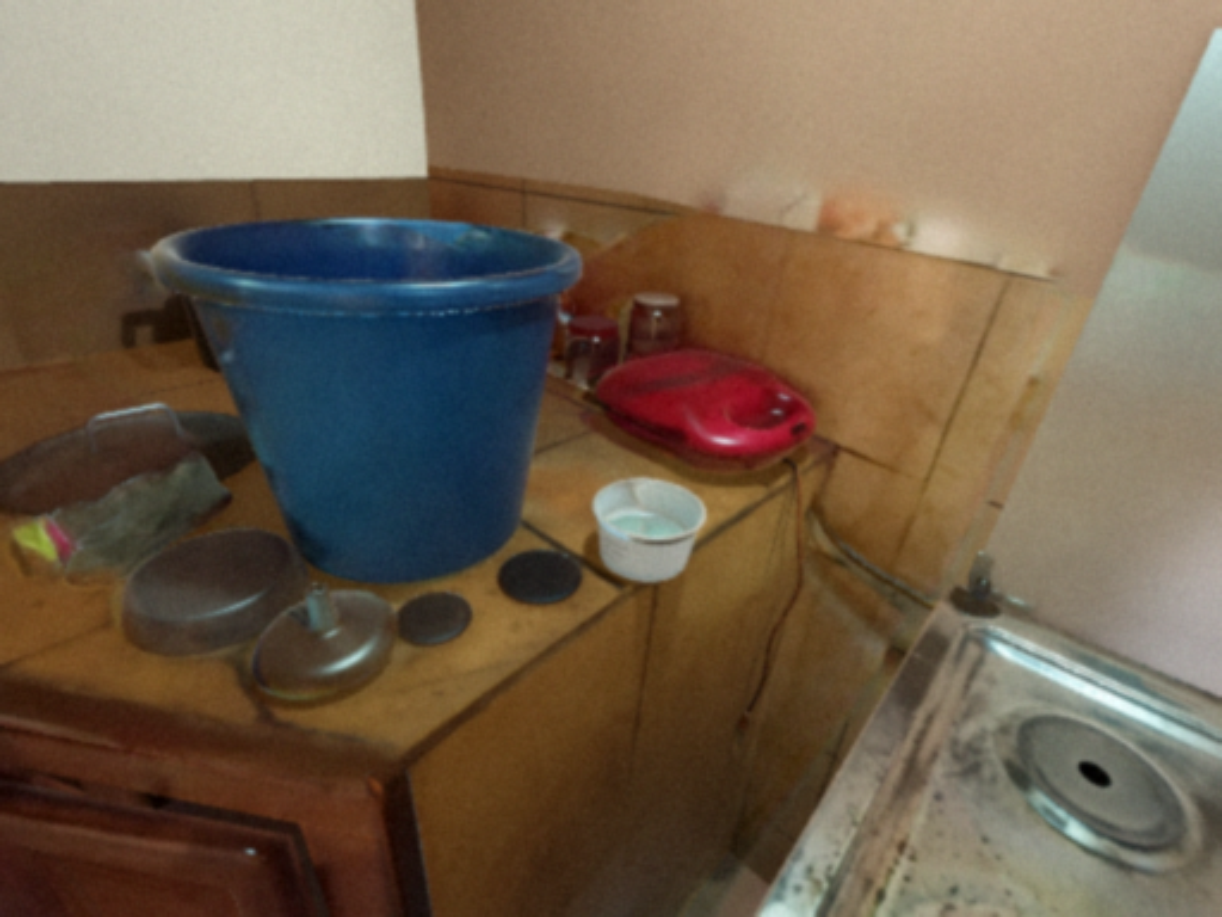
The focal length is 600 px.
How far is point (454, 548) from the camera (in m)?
0.52
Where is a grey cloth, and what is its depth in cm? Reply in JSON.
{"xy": [103, 538], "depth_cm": 53.2}
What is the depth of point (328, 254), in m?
0.58
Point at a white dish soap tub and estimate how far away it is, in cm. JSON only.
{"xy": [640, 540], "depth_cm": 51.5}
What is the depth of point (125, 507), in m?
0.58
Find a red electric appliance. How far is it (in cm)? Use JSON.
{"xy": [731, 435], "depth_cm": 68.1}
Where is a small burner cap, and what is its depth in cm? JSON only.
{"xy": [430, 629], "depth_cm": 46.7}
